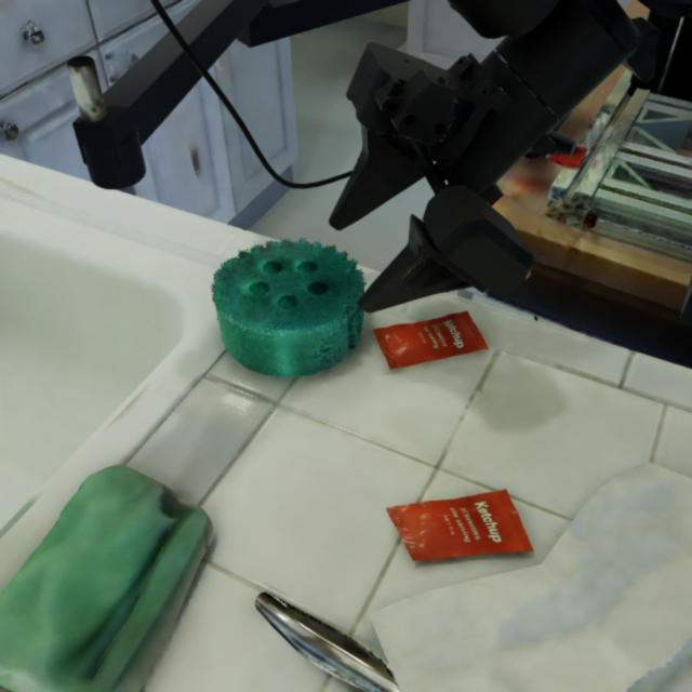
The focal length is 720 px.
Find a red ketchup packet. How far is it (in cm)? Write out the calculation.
Pixel: (470, 536)
Opposite edges: (401, 538), (519, 520)
Size in pixels = sqrt((519 - 401)^2 + (538 - 520)^2) = 119 px
Physical size: about 6.6 cm
Depth = focal length * physical size / size in pixels = 720 * 6.6 / 119 = 39.9 cm
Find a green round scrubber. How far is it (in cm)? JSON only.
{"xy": [290, 324], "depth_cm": 45.2}
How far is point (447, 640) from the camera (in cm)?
34.3
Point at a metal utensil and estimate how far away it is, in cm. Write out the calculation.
Pixel: (359, 661)
Opposite edges: (315, 664), (337, 629)
Size in pixels = sqrt((337 - 315)^2 + (664 - 629)^2) = 41 px
Physical size: about 1.9 cm
Depth = focal length * physical size / size in pixels = 720 * 1.9 / 41 = 33.4 cm
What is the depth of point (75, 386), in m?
0.65
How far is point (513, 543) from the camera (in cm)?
38.1
